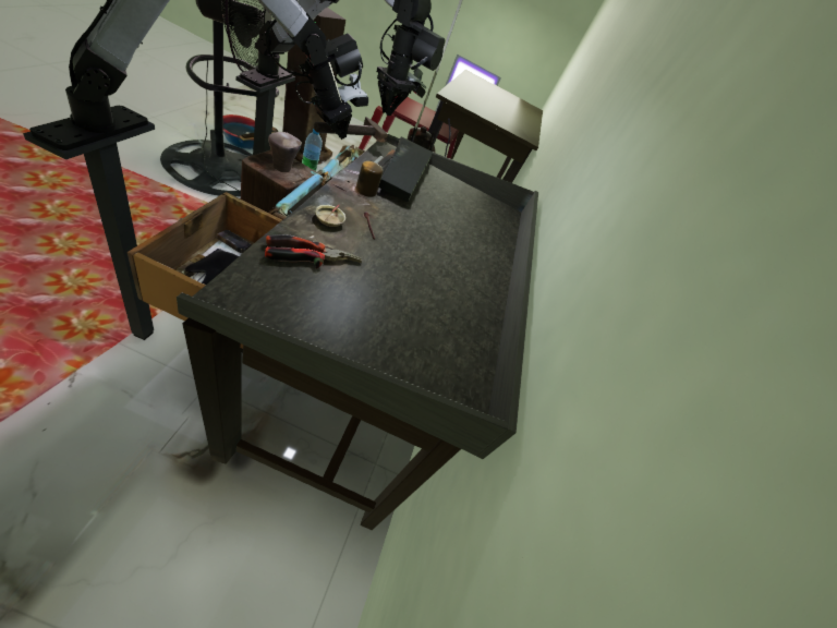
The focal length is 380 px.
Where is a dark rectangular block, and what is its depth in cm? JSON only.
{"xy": [411, 155], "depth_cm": 115.3}
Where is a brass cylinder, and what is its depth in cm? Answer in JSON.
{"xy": [368, 170], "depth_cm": 94.4}
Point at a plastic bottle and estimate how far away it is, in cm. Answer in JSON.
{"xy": [310, 154], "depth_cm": 200.3}
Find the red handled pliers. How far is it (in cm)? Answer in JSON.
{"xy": [292, 244], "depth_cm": 75.4}
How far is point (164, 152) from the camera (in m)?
1.848
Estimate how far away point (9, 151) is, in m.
1.515
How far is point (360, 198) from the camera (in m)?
0.979
